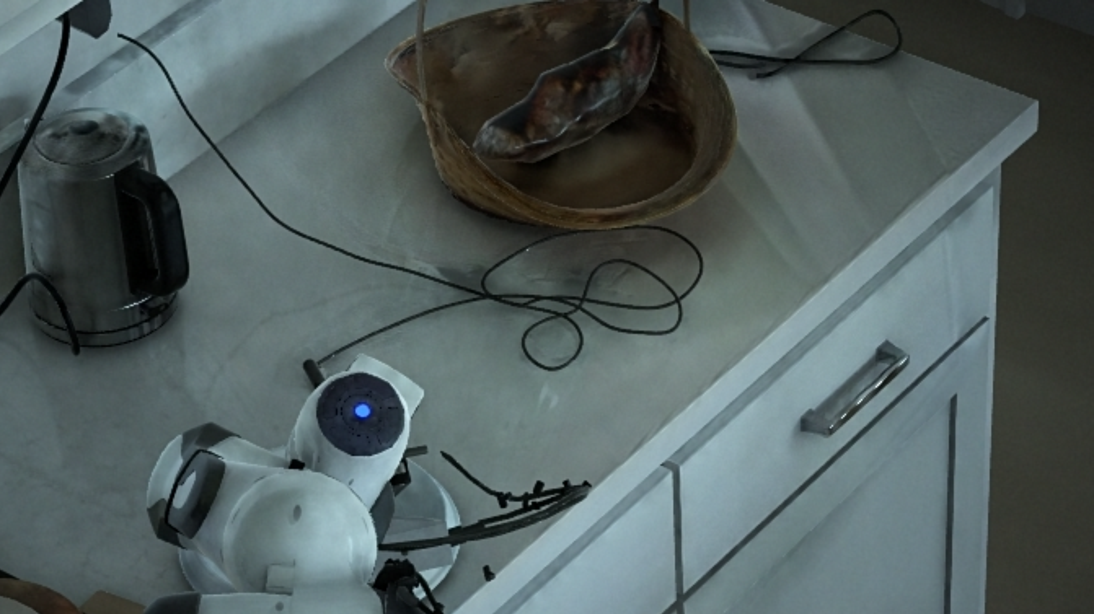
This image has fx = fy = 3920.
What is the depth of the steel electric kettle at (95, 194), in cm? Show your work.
Real size ≈ 20.9 cm
Edge pixels: (81, 107), (118, 332)
Apparent size = √((118 - 81)² + (332 - 107)²) = 228 px
Depth = focal length × real size / apparent size = 3920 × 20.9 / 228 = 359.3 cm
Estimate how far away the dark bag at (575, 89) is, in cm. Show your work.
Real size ≈ 7.4 cm
Edge pixels: (559, 66), (602, 128)
Apparent size = √((602 - 559)² + (128 - 66)²) = 75 px
Depth = focal length × real size / apparent size = 3920 × 7.4 / 75 = 386.8 cm
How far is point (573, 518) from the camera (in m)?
3.401
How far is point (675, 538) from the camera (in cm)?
361.8
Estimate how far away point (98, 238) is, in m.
3.542
